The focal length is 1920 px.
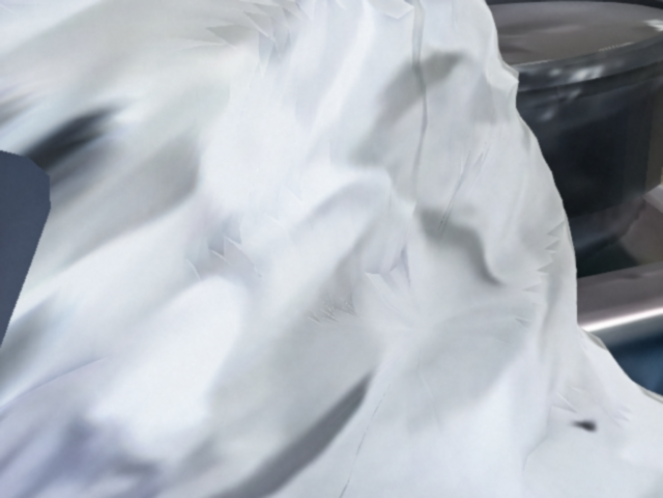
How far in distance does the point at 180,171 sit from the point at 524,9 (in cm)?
70.6

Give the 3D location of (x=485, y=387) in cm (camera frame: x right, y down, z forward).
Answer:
(6.3, 5.7, 78.4)

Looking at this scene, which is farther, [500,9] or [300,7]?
[500,9]

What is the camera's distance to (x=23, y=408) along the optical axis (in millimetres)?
754

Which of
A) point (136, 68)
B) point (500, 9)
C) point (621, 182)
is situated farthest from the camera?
point (500, 9)

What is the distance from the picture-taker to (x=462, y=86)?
78.3cm

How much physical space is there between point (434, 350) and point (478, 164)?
3.08 inches

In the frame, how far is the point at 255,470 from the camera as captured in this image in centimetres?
76.0

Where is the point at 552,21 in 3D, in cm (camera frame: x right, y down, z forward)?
(15.2, -15.6, 131.8)

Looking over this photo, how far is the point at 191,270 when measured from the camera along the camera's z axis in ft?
2.43

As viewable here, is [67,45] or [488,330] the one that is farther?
[488,330]

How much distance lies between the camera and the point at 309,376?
770mm

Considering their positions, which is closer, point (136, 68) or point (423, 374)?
point (136, 68)

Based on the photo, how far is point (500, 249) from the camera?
811 mm

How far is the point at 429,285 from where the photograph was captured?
784mm

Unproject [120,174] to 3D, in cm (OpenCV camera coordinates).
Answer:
(-7.8, -2.7, 70.8)

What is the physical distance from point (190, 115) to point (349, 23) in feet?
0.24

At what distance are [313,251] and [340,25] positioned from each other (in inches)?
3.63

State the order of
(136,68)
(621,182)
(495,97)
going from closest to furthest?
1. (136,68)
2. (495,97)
3. (621,182)

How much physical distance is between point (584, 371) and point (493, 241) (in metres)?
0.08

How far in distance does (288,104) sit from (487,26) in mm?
129

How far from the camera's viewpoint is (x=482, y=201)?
0.80 metres

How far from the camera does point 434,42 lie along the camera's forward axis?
774 mm
